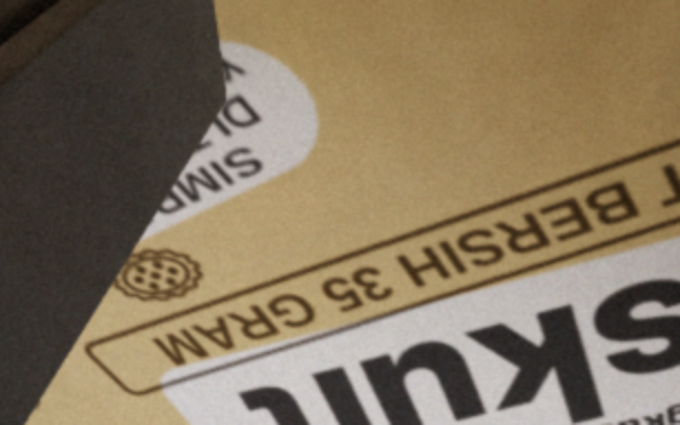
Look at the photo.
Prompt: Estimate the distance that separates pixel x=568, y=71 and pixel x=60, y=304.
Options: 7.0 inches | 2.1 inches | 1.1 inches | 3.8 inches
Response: 3.8 inches

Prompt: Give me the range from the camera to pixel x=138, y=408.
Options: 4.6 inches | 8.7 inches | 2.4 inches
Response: 8.7 inches

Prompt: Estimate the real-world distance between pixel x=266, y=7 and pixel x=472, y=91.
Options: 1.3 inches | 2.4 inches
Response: 1.3 inches

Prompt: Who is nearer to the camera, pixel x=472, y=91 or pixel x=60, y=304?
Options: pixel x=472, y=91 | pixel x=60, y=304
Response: pixel x=60, y=304

